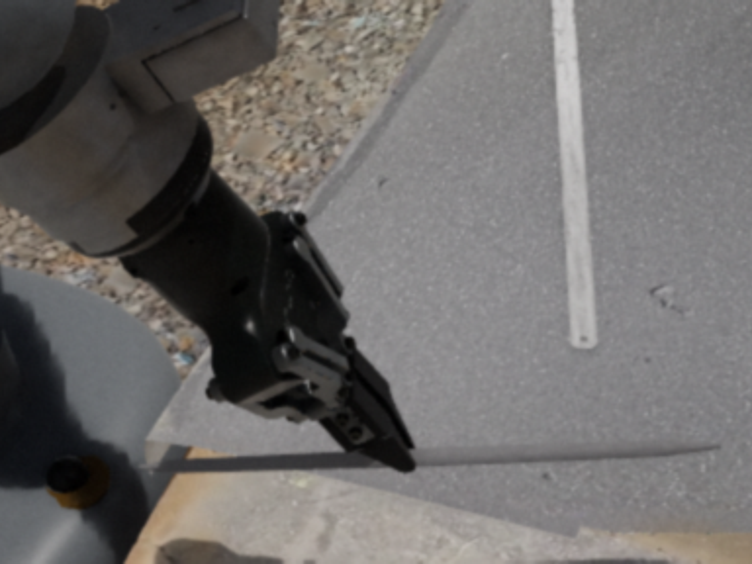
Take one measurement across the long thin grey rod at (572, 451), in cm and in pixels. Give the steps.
Actual span ≈ 13.1 cm
Edges: (413, 457), (720, 447)
Span in the image = √((720 - 413)² + (457 - 447)²) = 307 px
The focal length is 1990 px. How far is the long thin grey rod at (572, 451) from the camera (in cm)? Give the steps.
Depth = focal length × actual span / span in the image = 1990 × 13.1 / 307 = 84.9 cm
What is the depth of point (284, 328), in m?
0.775
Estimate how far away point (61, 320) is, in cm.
202.6
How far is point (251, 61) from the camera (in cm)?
68.4
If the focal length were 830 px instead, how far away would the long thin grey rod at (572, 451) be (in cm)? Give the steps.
Depth = focal length × actual span / span in the image = 830 × 13.1 / 307 = 35.4 cm
